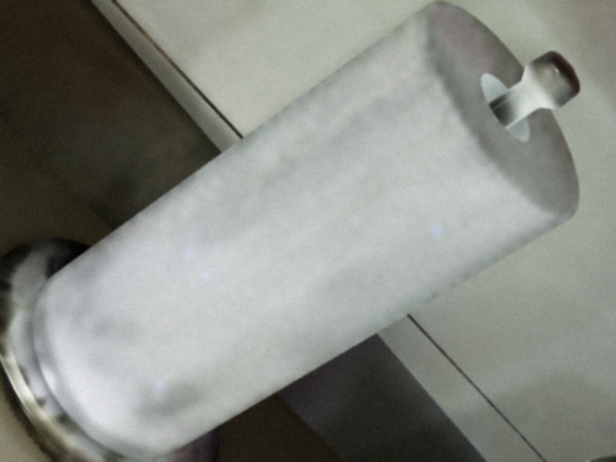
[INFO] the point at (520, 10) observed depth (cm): 79
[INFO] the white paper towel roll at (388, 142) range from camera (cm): 65
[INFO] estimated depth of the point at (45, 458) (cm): 76
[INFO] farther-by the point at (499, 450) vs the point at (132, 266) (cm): 23
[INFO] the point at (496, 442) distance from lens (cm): 97
